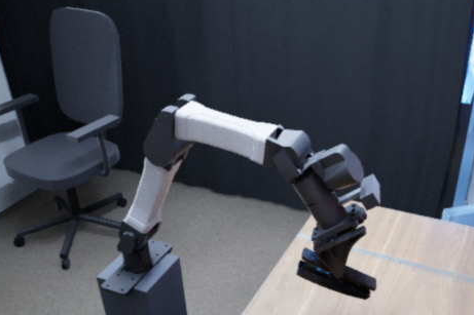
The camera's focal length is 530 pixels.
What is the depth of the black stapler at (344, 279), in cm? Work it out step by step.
Real size ~ 14.8 cm
Edge pixels: (299, 260), (370, 291)
Size in pixels = sqrt((370 - 299)**2 + (291 - 260)**2) = 77 px
Distance = focal length * real size / size in pixels = 530 * 14.8 / 77 = 101.9 cm
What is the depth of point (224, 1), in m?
2.586
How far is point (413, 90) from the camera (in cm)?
243.8
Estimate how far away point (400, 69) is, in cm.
241.2
